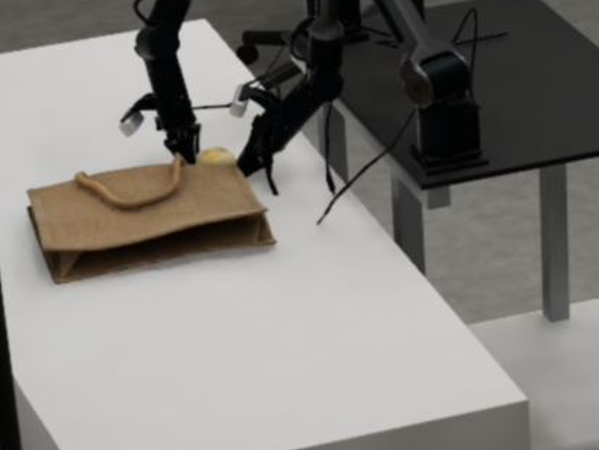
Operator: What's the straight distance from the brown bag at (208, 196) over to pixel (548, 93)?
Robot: About 2.0 ft
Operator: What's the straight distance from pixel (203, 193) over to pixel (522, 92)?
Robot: About 1.9 ft
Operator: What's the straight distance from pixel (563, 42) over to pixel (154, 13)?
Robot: About 2.4 ft
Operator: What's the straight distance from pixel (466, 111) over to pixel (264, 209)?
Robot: About 1.2 ft
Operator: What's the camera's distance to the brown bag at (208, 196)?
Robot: About 13.8 ft
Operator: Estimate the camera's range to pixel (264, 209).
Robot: About 13.5 ft
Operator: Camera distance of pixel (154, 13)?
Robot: About 14.3 ft
